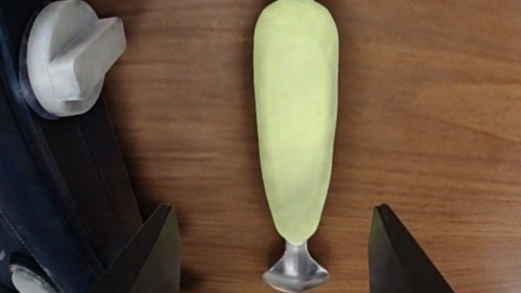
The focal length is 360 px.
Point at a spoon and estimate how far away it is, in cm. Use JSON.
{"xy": [297, 115], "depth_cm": 8.9}
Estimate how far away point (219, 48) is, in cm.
9.4
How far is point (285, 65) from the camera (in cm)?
8.0
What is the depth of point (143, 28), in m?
0.09
